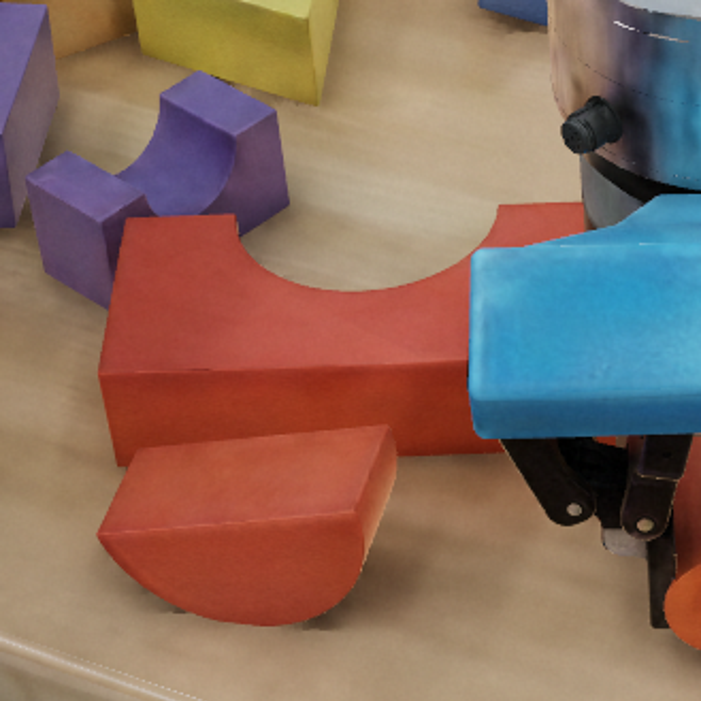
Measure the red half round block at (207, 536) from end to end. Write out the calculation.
True size ~ 8.0 cm
Opposite edges: (102, 547), (379, 520)
Size in the image = sqrt((379 - 102)**2 + (547 - 520)**2) = 278 px
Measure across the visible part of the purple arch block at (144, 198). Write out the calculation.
True size ~ 8.7 cm
Opposite edges: (42, 260), (276, 119)
Size in the image = sqrt((276 - 42)**2 + (260 - 119)**2) = 273 px
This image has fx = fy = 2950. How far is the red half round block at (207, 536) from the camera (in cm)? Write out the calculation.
Distance from the camera = focal length * true size / size in the image = 2950 * 8.0 / 278 = 84.9 cm
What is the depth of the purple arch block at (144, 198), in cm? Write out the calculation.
Distance from the camera = focal length * true size / size in the image = 2950 * 8.7 / 273 = 94.0 cm
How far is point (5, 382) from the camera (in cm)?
90.8
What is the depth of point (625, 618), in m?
0.82
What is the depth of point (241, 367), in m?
0.85
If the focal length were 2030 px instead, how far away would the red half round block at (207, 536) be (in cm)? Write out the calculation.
Distance from the camera = focal length * true size / size in the image = 2030 * 8.0 / 278 = 58.4 cm
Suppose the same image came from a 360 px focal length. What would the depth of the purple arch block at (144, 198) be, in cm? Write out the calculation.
Distance from the camera = focal length * true size / size in the image = 360 * 8.7 / 273 = 11.5 cm
